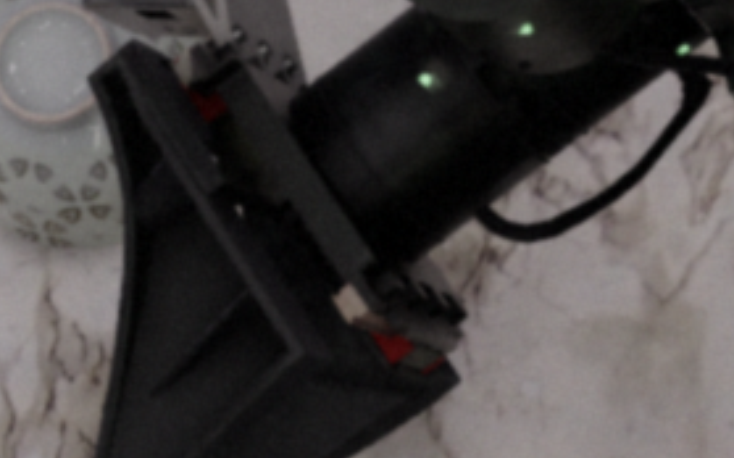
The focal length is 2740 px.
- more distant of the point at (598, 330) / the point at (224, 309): point at (598, 330)
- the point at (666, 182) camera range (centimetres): 104
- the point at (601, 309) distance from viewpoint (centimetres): 103
